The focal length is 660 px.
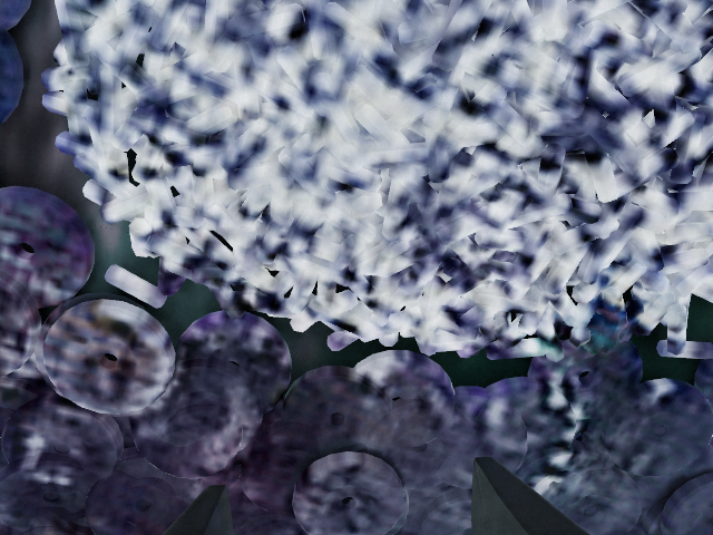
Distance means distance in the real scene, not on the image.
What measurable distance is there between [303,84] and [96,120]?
3.0cm

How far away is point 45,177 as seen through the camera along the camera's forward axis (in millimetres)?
101

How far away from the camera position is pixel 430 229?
0.316 feet

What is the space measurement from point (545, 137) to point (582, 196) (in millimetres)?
11

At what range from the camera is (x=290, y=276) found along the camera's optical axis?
10.4 cm

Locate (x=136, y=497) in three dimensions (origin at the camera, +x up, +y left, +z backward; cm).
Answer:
(-4.2, 4.0, -12.0)

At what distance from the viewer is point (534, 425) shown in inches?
4.63

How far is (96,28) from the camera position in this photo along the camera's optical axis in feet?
0.285

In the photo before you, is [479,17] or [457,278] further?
[457,278]

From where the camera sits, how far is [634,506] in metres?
0.125

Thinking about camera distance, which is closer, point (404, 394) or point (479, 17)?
point (479, 17)

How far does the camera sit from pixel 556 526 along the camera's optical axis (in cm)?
7.9

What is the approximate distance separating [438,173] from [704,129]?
38 millimetres

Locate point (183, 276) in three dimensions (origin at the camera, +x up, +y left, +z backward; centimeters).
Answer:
(-0.1, 2.7, -10.4)

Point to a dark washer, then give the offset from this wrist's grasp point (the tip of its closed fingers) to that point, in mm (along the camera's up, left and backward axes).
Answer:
(341, 468), offset (4, 2, -4)

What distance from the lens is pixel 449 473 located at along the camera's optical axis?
12.0cm

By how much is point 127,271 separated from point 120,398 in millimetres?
20

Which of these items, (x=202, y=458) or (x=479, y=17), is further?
(x=202, y=458)
